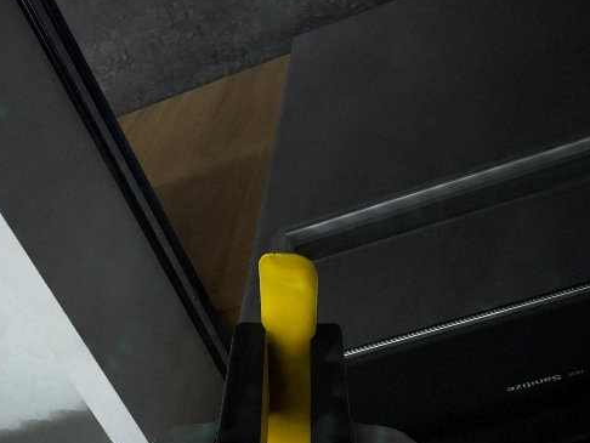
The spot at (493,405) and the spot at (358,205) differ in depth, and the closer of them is the spot at (493,405).
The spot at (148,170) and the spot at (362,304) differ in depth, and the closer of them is the spot at (362,304).
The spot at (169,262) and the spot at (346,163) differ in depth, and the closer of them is the spot at (169,262).
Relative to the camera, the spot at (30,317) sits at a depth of 22.6 centimeters.
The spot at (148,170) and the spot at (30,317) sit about 43.6 centimeters from each other.
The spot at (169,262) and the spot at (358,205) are 9.5 centimeters apart.
